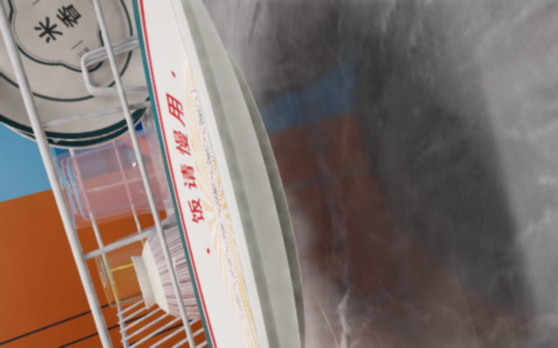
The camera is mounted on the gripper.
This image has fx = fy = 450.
Comparing the white plate at pixel [202, 126] with the white dish rack at pixel [102, 329], the nearer to the camera is the white plate.
Of the spot at [226, 244] and the spot at [548, 107], the one in front from the camera's view is the spot at [548, 107].
The picture puts the spot at [276, 246] at a depth of 0.074 m.
